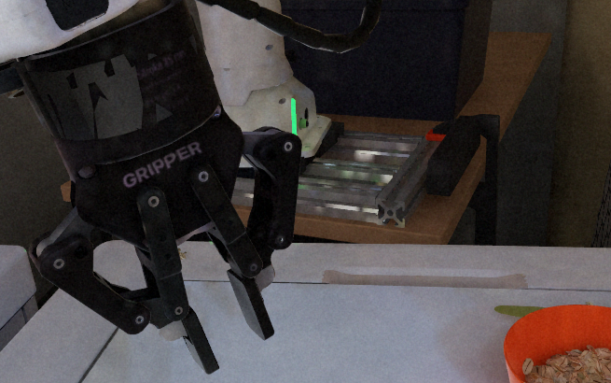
Query: Please tell me the depth of the spot at pixel (492,47) as seen from the camera. I need it in cm.
Result: 172.5 cm
Query: The spot at pixel (297,275) — depth in cm?
Result: 64.3 cm
Query: hey which is further back, the spot at pixel (572,211) or the spot at pixel (131,329)
Result: the spot at pixel (572,211)
Query: Taking depth into account, what's the distance between the spot at pixel (297,275) and the spot at pixel (73,252) in cm?
Result: 36.1 cm
